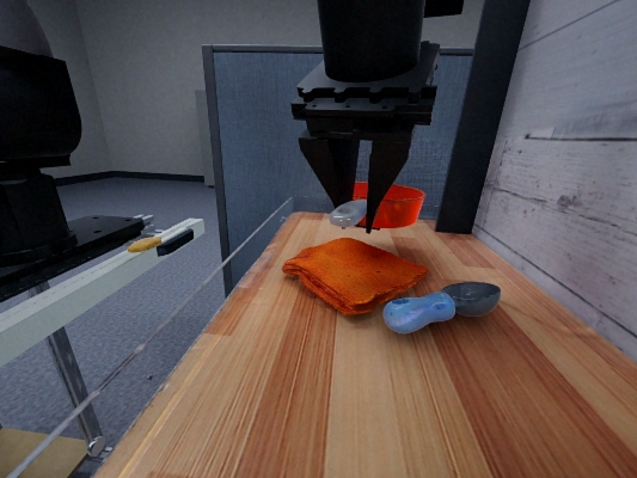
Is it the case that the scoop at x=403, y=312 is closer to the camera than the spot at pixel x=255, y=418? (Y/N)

N

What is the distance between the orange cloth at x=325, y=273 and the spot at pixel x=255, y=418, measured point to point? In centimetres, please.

roughly 12.0cm

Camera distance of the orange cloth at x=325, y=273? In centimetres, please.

roughly 21.8cm

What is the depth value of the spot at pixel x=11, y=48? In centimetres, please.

roughly 16.6cm

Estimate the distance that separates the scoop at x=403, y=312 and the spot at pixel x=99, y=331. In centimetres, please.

roughly 125.3cm

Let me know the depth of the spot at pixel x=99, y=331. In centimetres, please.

roughly 100.6cm

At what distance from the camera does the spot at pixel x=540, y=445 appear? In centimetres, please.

roughly 10.9cm

